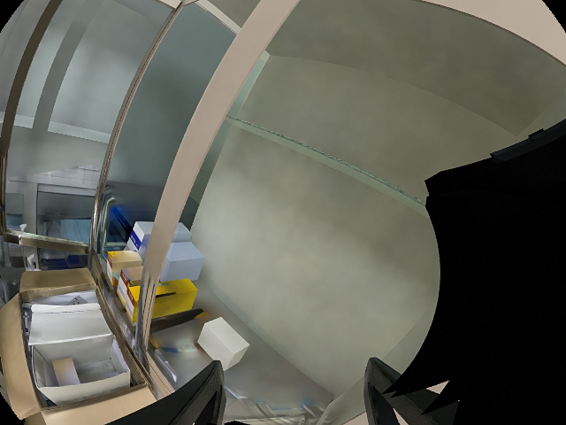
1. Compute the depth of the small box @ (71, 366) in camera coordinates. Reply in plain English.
Seen from the camera, the small box @ (71, 366) lies at a depth of 292 millimetres.
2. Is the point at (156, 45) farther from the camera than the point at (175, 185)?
yes
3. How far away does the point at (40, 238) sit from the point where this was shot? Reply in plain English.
The estimated depth of the point at (40, 238) from the camera is 421 millimetres.
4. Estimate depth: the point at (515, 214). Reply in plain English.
The estimated depth of the point at (515, 214) from the camera is 12 millimetres.
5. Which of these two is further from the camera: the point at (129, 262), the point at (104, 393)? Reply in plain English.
Comparing the point at (104, 393) and the point at (129, 262), the more distant object is the point at (129, 262).
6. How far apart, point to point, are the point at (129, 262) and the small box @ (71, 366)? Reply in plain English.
The estimated distance from the small box @ (71, 366) to the point at (129, 262) is 345 millimetres.
